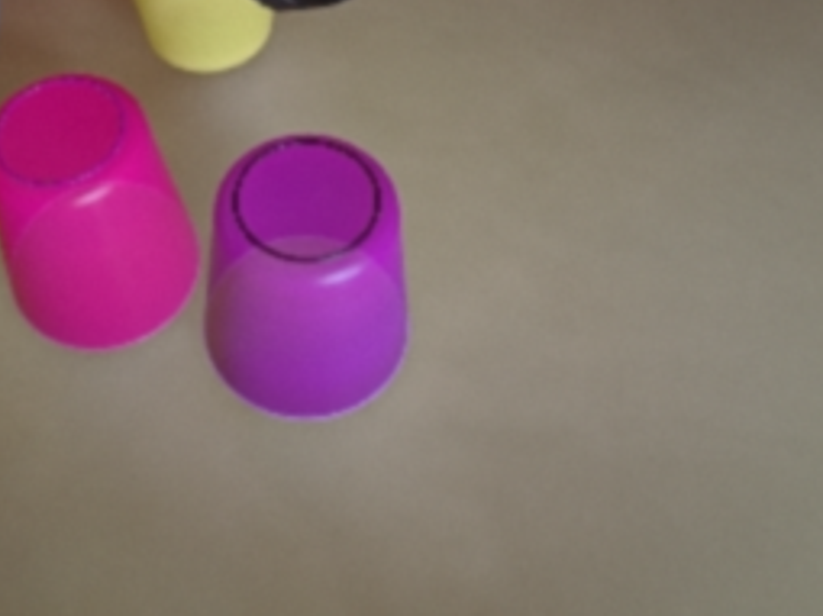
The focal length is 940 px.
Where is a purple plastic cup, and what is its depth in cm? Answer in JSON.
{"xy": [288, 269], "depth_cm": 27.2}
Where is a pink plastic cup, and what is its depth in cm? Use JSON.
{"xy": [104, 166], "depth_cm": 28.8}
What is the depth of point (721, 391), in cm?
34.9
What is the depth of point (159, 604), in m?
0.303
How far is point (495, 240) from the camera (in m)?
0.379
